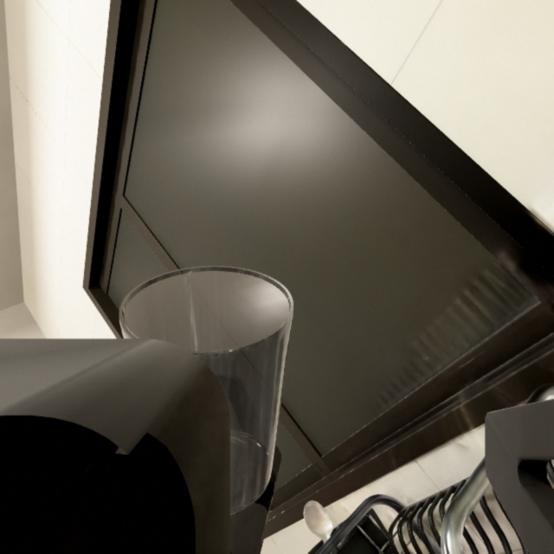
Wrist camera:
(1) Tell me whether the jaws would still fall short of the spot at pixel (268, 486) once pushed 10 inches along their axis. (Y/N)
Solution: N
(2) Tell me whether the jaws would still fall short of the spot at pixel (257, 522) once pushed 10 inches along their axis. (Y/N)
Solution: N
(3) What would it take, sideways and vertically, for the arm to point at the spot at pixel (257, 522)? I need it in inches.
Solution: Left 0.3 inches, down 3.8 inches
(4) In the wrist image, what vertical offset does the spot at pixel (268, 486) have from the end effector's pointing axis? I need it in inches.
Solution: Down 3.8 inches
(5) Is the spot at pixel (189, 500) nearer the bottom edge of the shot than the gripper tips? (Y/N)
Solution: Y
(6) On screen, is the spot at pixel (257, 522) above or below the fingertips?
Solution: Below
